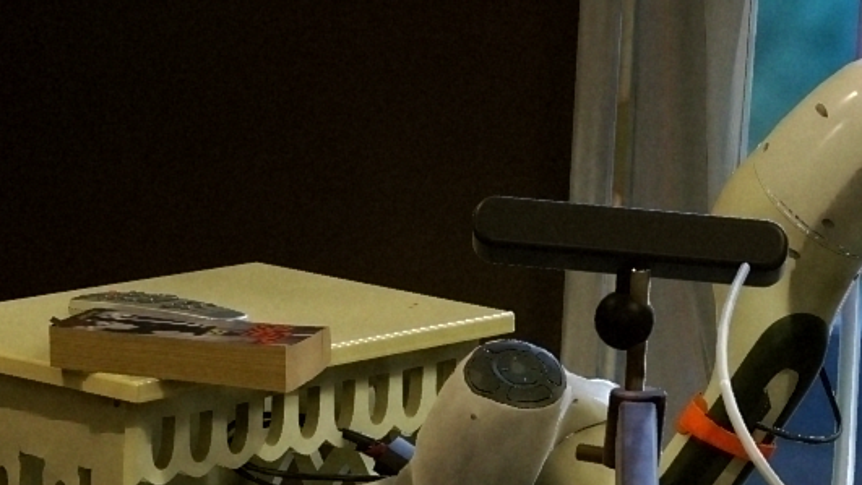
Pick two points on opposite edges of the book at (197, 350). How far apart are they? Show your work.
True size ≈ 19.7 cm
Opposite edges: (48, 338), (331, 361)
Size in pixels = √((331 - 48)² + (361 - 338)²) = 284 px
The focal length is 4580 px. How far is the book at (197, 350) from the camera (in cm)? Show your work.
Depth = focal length × true size / size in pixels = 4580 × 19.7 / 284 = 317.7 cm
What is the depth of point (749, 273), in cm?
250.8
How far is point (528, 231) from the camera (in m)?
2.51
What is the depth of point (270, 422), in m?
3.33
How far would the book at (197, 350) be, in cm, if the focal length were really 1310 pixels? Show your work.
Depth = focal length × true size / size in pixels = 1310 × 19.7 / 284 = 90.9 cm
